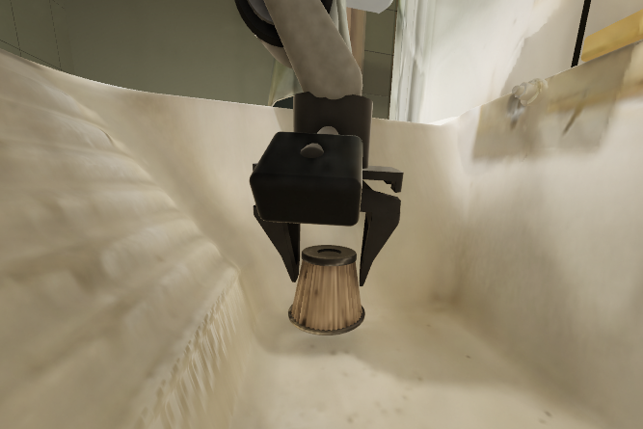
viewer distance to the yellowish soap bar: 0.16 metres
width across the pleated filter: 0.06 metres
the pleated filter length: 0.08 metres
